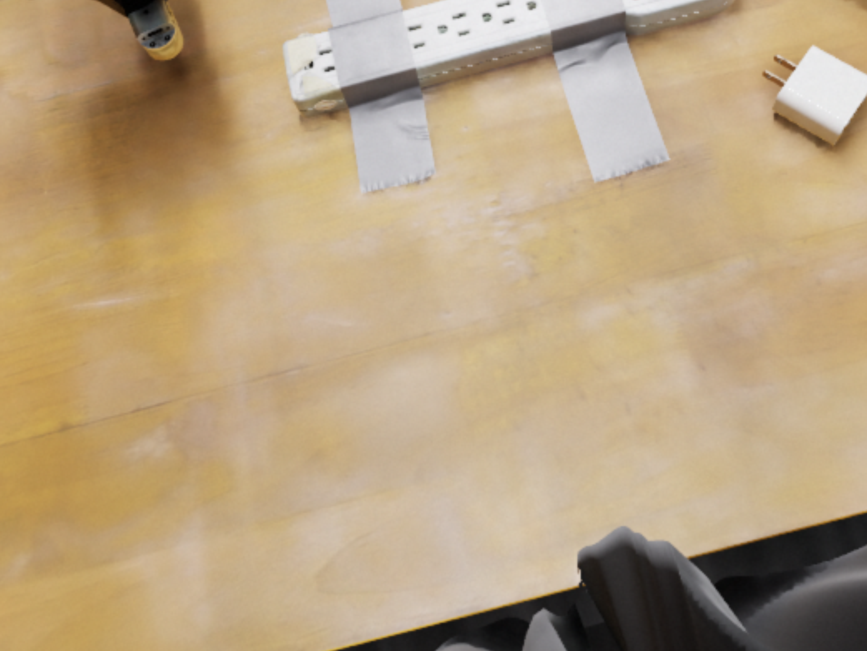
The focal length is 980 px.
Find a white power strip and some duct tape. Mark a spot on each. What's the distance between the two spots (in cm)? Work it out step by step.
White power strip: at (470, 37), depth ≈ 59.4 cm
Duct tape: at (365, 9), depth ≈ 63.8 cm
Gap across the image ≈ 7.5 cm
Depth gap = 63.8 − 59.4 = 4.4 cm
Straight-line distance = √(gap across the image² + depth gap²) = √(7.5² + 4.4²) = 8.7 cm
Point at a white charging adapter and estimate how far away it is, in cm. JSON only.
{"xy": [834, 100], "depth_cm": 55.9}
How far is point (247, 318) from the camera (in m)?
0.574
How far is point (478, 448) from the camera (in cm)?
53.7
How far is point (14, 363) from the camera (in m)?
0.577
